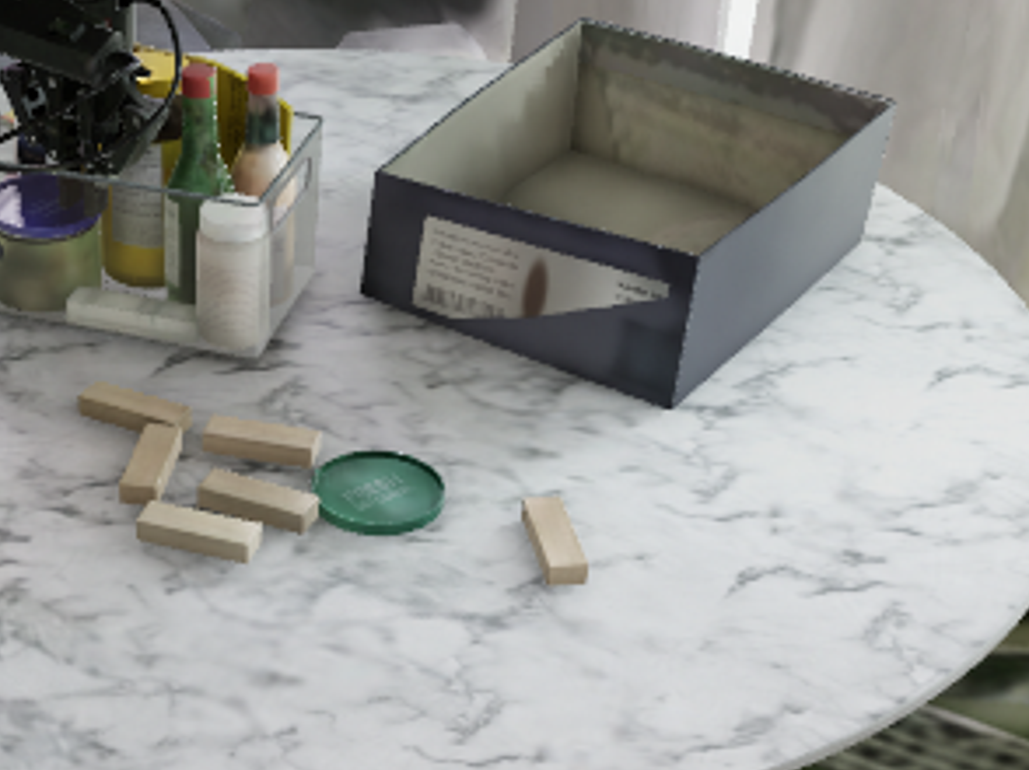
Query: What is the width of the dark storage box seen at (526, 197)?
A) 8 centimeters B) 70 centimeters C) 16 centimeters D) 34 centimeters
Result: D
